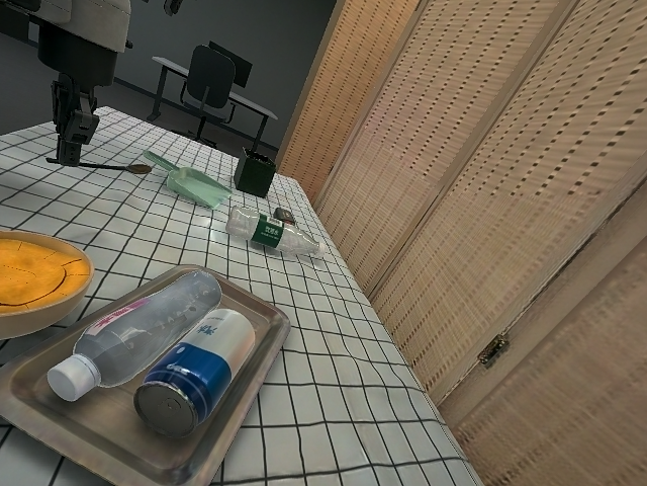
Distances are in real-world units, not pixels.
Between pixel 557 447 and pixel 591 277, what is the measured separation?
22.5cm

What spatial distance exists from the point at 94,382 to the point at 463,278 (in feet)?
1.805

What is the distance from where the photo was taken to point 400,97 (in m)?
0.965

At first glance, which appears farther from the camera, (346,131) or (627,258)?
(346,131)

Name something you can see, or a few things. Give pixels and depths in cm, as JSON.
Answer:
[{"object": "green dustpan", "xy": [208, 186], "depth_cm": 73.2}, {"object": "translucent bottle", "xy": [170, 317], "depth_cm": 28.0}, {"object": "bowl", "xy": [40, 320], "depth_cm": 23.4}, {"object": "black box", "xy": [258, 170], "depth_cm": 80.5}, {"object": "spoon", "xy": [140, 169], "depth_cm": 50.5}]

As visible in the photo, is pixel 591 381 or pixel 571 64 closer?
pixel 591 381

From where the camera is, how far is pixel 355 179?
1070 millimetres

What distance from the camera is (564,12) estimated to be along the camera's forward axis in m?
0.629

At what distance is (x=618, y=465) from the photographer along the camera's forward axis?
13.16 inches

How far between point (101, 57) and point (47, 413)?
1.295ft

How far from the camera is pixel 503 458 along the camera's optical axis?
0.402m

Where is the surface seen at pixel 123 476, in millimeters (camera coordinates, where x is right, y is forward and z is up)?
(-138, 196, -161)

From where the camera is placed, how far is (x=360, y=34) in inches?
51.37

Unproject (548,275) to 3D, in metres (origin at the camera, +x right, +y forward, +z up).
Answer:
(0.289, 0.365, -0.042)

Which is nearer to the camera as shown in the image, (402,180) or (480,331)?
(480,331)

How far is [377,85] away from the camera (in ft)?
3.418

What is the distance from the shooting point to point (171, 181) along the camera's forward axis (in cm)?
61.2

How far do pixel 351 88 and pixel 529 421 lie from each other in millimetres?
1439
